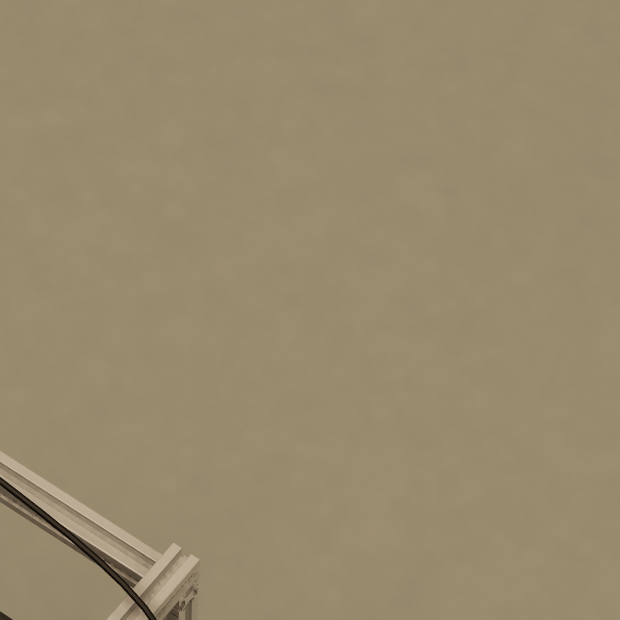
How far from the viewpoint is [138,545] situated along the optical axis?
245.5 cm

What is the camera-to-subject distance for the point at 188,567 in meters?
2.425

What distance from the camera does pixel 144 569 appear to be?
2.446 meters

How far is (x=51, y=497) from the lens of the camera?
2.477 metres

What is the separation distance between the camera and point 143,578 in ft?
7.939

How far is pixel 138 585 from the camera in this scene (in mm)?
2417

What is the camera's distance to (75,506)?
2469 mm

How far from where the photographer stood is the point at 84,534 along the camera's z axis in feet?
8.065

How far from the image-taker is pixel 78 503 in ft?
8.104
